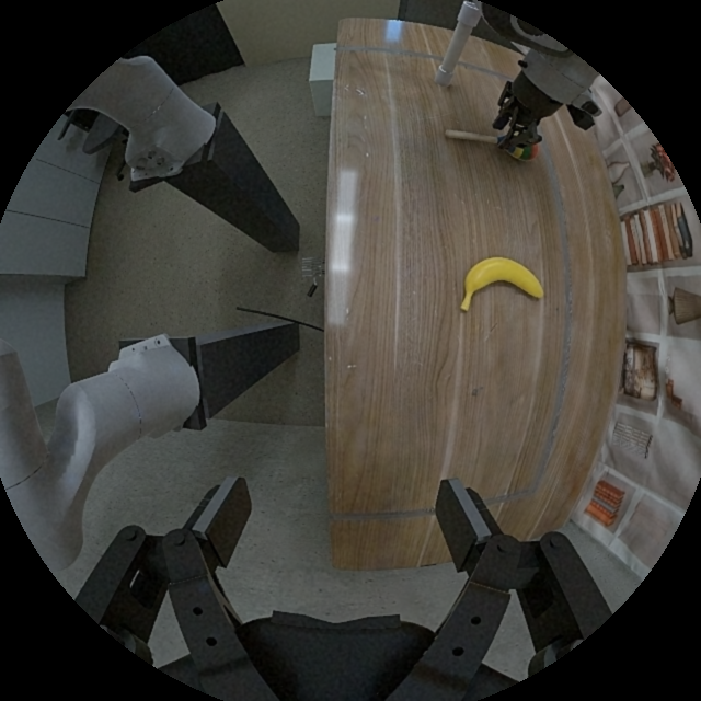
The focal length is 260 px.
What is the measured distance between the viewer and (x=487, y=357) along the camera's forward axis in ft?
1.296

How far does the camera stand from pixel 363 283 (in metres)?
0.380

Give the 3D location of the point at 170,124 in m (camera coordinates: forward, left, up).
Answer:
(0.229, 0.299, 0.375)

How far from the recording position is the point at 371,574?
468mm

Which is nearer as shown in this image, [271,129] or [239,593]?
[239,593]

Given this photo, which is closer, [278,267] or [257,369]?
[257,369]

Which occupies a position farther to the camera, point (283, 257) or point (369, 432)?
point (283, 257)

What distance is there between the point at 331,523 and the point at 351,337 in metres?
0.386

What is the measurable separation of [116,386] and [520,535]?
934 millimetres

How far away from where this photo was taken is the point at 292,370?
129.7 centimetres

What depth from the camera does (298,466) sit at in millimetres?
961

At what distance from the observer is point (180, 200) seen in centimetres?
114.7

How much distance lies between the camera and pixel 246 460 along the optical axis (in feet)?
3.165

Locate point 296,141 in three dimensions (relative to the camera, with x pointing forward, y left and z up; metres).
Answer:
(1.098, 0.308, 1.184)

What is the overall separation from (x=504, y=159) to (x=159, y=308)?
1.729 m

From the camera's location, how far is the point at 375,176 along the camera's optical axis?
0.351 m

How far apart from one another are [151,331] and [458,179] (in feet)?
5.625

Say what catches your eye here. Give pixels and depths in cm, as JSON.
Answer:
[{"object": "yellow toy banana", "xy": [490, 275], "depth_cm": 34.1}, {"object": "white pipe", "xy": [445, 76], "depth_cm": 27.5}]
